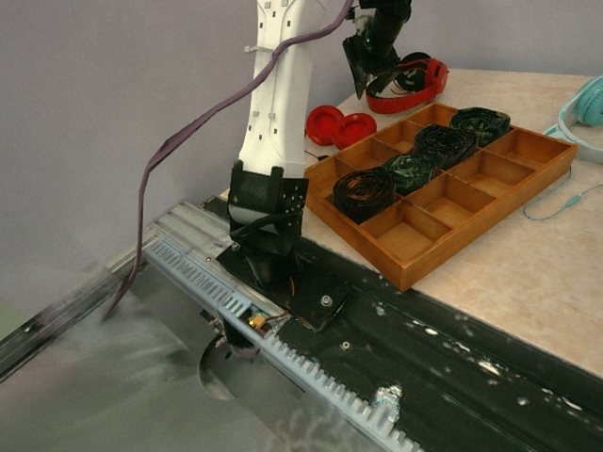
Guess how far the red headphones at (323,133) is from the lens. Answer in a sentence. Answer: The camera is 26.7 inches from the red headphones at (323,133).
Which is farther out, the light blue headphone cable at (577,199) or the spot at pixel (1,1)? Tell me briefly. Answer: Farther: the light blue headphone cable at (577,199)
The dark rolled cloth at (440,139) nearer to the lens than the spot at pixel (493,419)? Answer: No
